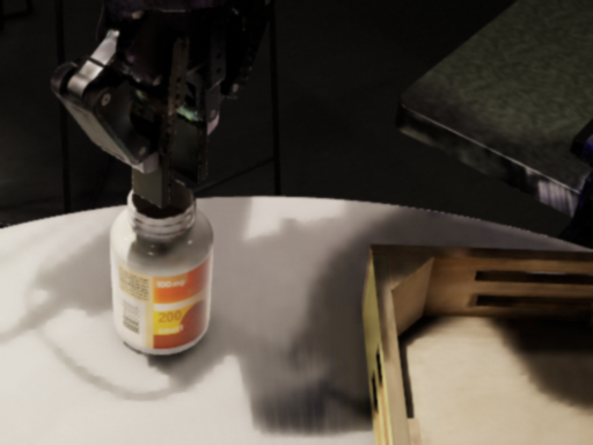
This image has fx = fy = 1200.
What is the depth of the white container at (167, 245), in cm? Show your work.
True size ≈ 5.5 cm
Edge pixels: (111, 266), (211, 266)
Size in the image = 211 - 111 = 100 px
Depth = focal length · true size / size in the image = 1200 · 5.5 / 100 = 66.0 cm
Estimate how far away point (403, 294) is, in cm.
68.0
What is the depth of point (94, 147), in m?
2.549
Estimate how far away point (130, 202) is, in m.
0.635
